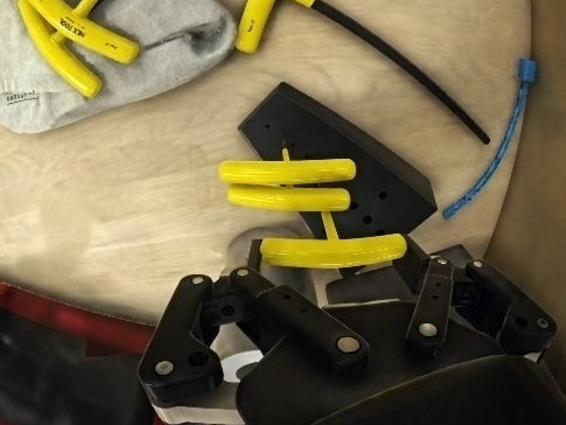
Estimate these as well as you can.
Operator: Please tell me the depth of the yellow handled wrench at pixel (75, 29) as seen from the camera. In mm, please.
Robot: 142 mm
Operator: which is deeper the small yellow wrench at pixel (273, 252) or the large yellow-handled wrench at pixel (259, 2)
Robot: The large yellow-handled wrench
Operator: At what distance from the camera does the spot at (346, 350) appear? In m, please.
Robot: 0.065 m
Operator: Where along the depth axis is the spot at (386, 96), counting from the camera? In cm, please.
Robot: 23.9 cm
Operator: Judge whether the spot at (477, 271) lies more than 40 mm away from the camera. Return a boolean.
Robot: True
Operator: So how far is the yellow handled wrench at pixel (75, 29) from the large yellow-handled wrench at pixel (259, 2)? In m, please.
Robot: 0.147 m
